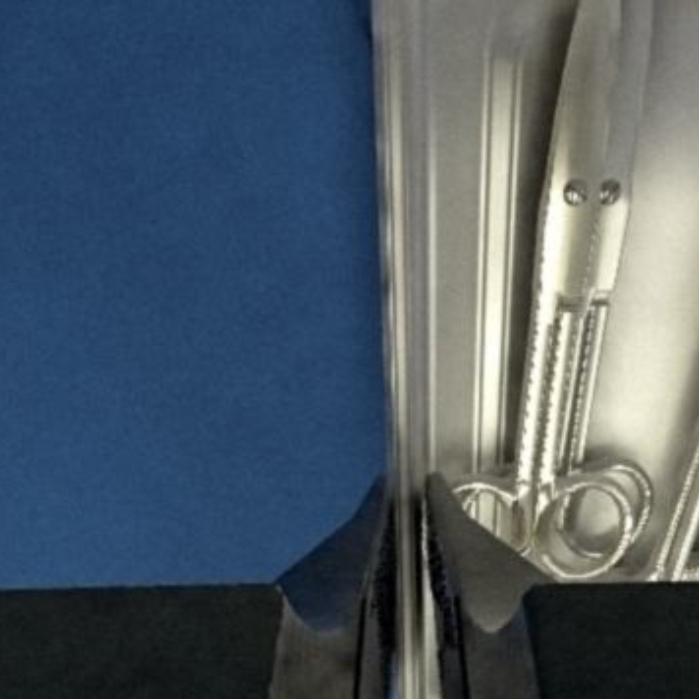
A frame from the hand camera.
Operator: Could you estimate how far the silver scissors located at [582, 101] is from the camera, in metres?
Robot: roughly 0.134 metres
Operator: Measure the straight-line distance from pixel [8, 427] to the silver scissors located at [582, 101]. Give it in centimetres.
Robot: roughly 15.3 centimetres
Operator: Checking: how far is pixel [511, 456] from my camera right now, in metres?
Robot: roughly 0.168 metres
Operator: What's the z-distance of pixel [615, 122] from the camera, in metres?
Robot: roughly 0.140 metres
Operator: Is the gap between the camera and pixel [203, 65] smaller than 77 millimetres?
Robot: nope
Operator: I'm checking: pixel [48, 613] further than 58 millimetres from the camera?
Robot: nope
